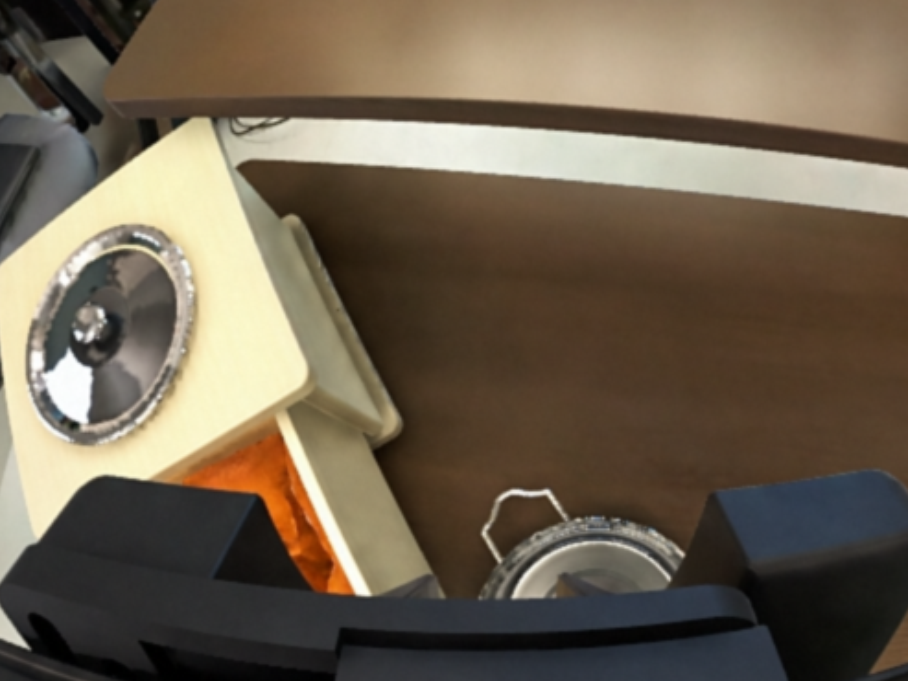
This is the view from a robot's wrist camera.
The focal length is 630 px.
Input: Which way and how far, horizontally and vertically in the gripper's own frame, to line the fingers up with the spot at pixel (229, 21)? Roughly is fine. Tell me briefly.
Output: Move the gripper 5 in left and 6 in up.
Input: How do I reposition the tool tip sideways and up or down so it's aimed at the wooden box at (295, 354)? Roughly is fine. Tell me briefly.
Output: Correction is 3 in left and 1 in up.
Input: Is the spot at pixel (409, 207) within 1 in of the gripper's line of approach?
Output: no
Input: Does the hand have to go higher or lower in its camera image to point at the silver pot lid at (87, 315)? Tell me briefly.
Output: Up, in the image.
